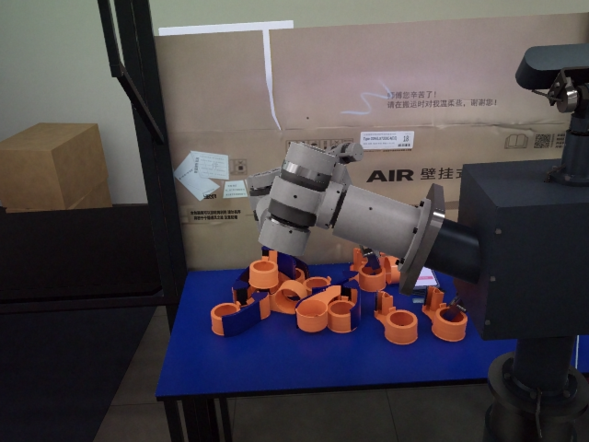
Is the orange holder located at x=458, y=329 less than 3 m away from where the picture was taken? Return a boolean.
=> True
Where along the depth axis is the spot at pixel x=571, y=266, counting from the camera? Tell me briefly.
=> That's 0.77 m.
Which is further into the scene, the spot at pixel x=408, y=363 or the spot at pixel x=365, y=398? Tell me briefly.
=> It would be the spot at pixel x=365, y=398.
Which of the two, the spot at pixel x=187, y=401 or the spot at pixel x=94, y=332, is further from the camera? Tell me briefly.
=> The spot at pixel x=94, y=332 is deeper.
